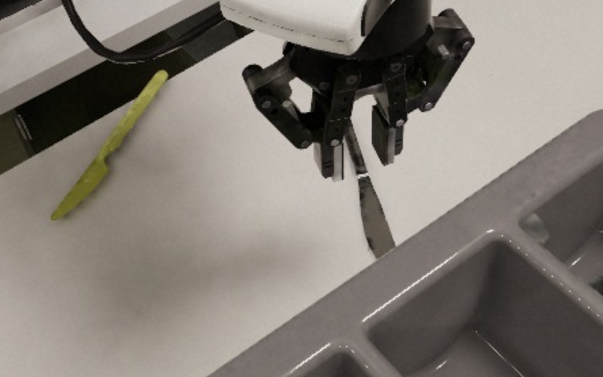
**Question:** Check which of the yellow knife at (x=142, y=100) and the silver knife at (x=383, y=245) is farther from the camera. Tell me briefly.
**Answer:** The farther one is the yellow knife.

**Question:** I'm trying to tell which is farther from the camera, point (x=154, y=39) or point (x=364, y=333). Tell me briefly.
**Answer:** It would be point (x=154, y=39).

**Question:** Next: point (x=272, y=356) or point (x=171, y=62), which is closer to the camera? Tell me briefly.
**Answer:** The closer one is point (x=272, y=356).

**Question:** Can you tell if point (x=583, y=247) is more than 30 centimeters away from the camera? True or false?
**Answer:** True

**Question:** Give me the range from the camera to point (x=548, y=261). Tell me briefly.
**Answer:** It's about 54.6 centimeters away.

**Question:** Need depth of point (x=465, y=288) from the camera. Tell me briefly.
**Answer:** It's roughly 58.0 centimeters from the lens.

